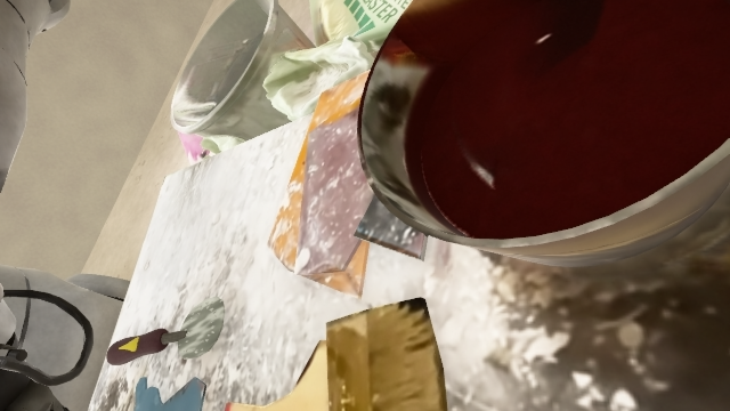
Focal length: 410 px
In the real scene, the surface at column 427, row 54 and the scraper near column 207, row 330 are separated by 29 centimetres, point to point.
The scraper near column 207, row 330 sits 37 centimetres from the camera.
In this image, the depth of the surface at column 10, row 303 is roughly 48 centimetres.
A straight line from the surface at column 66, row 298 to the surface at column 464, row 22 would be 56 centimetres long.
The distance between the lens and the surface at column 703, row 3 is 18 centimetres.
